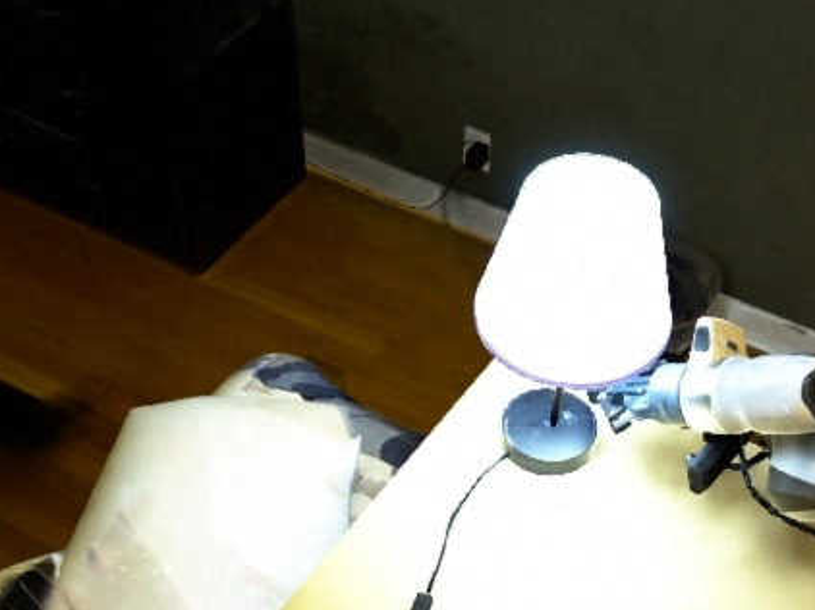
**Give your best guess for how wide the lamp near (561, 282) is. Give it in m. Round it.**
0.2 m

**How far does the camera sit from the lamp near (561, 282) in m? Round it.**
1.4 m

